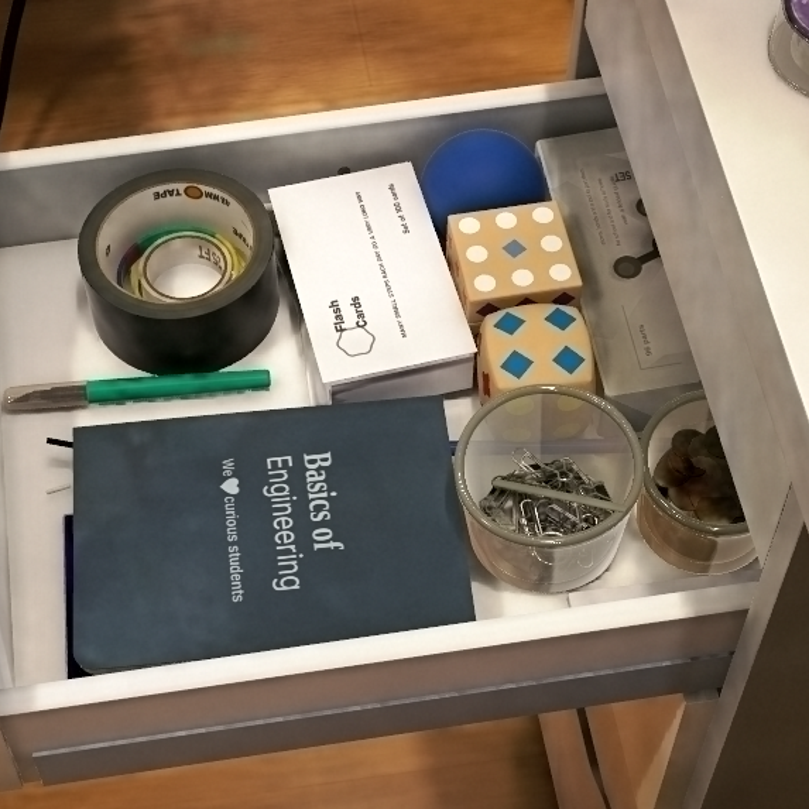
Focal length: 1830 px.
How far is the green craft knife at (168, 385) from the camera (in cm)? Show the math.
Physical size ≈ 9.0 cm
Opposite edges: (89, 392), (270, 378)
Size in the image = sqrt((270 - 89)^2 + (392 - 378)^2) = 182 px
Depth = focal length * physical size / size in the image = 1830 * 9.0 / 182 = 90.5 cm
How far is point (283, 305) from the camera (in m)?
0.949
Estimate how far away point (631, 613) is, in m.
0.771
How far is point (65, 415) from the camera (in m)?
0.914
